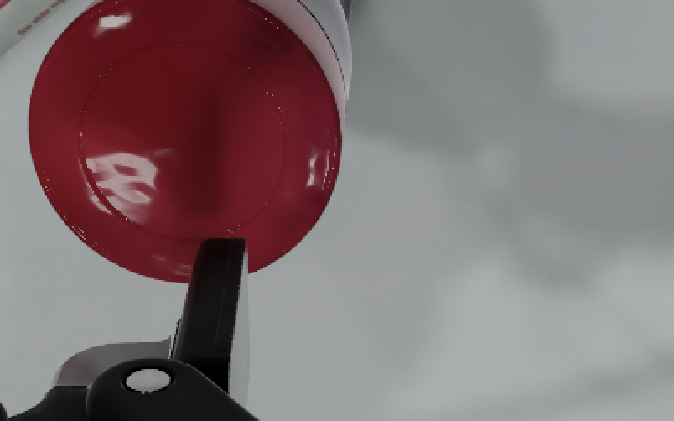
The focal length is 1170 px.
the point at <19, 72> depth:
30.3 cm
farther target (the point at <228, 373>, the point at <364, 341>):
The point at <364, 341>
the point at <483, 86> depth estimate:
30.0 cm
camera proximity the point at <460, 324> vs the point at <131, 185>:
The point at <131, 185>
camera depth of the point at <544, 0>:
29.2 cm
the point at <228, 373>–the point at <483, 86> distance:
19.1 cm
